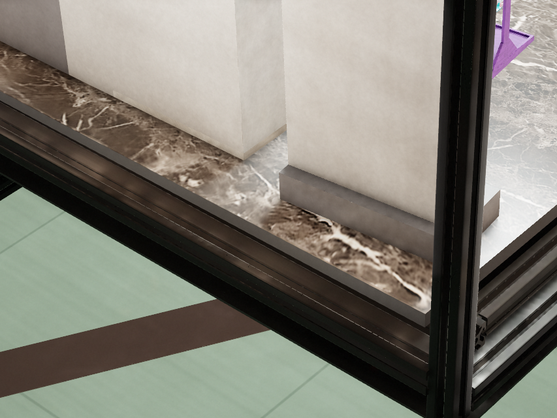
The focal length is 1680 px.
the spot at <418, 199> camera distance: 1.58 meters
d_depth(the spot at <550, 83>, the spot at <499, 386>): 0.26 meters
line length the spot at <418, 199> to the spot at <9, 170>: 0.52 meters
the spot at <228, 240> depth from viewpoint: 1.66 meters
